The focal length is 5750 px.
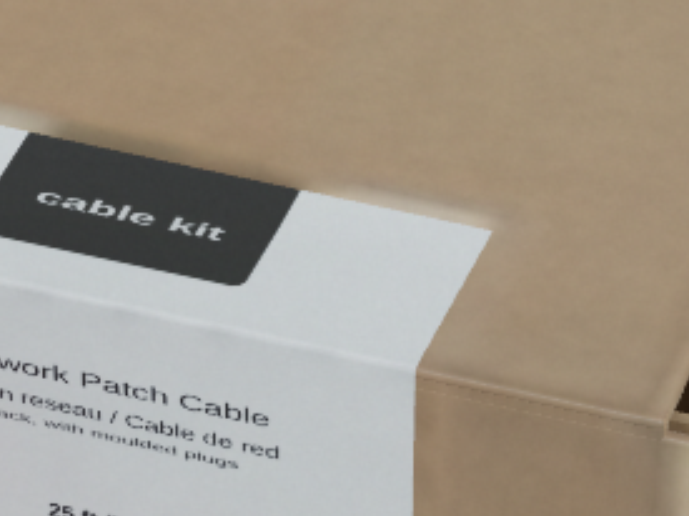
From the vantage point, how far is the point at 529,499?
1061mm

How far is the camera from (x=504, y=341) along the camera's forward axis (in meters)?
1.06

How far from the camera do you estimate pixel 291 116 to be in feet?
3.66

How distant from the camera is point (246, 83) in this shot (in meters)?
1.12

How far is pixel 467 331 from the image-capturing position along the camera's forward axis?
1062mm

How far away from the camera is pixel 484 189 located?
1098mm

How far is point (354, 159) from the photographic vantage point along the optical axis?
1105mm

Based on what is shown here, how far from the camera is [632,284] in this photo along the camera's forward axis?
3.524 ft
